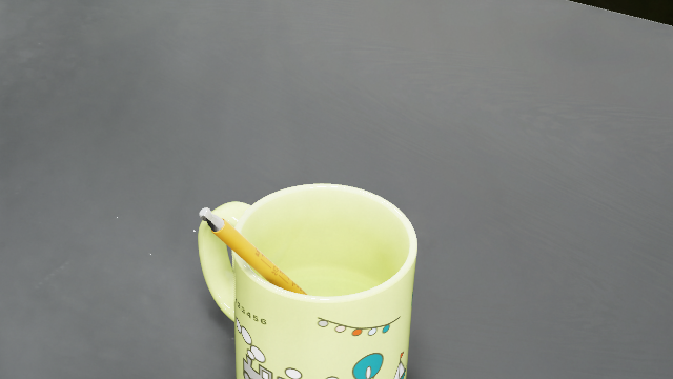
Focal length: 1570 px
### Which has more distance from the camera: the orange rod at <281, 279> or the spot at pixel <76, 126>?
spot at pixel <76, 126>

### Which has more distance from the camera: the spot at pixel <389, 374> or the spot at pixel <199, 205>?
spot at pixel <199, 205>

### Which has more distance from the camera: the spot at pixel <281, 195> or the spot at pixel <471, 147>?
spot at pixel <471, 147>

